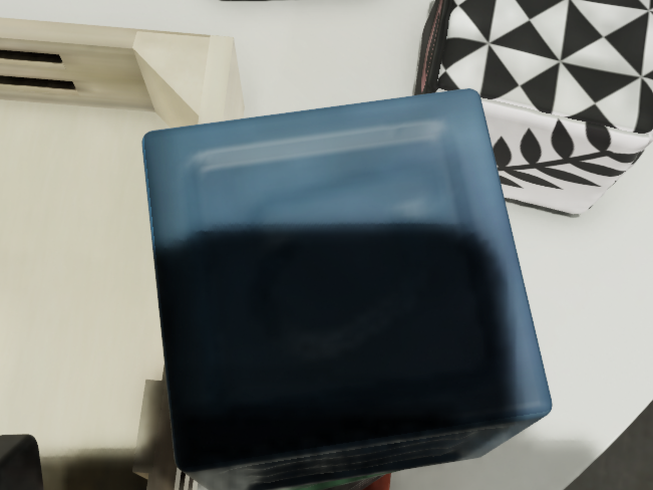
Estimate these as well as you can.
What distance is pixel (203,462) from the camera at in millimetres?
roughly 118 mm

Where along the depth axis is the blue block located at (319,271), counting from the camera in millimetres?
roughly 128 mm

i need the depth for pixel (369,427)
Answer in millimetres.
roughly 120 mm

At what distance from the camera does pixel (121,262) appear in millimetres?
roughly 350 mm

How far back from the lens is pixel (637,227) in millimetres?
roughly 362 mm

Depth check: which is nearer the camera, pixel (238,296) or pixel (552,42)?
pixel (238,296)

